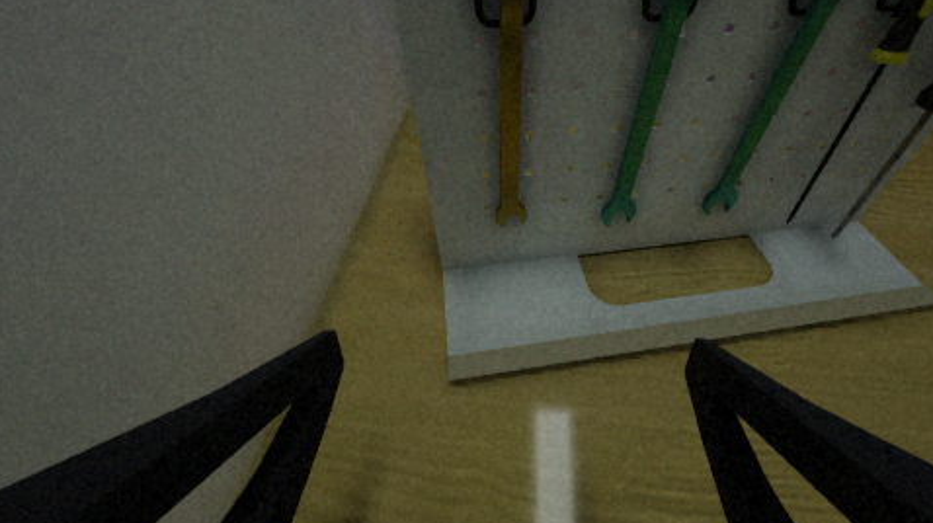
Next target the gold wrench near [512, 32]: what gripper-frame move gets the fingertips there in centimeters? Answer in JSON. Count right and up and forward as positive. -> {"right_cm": -0.3, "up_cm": 7.8, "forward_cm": 11.6}
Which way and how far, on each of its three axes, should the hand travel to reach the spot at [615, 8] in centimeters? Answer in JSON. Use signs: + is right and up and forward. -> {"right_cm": 4.6, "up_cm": 8.7, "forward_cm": 13.4}
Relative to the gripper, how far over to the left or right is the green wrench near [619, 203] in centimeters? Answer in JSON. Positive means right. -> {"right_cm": 6.9}
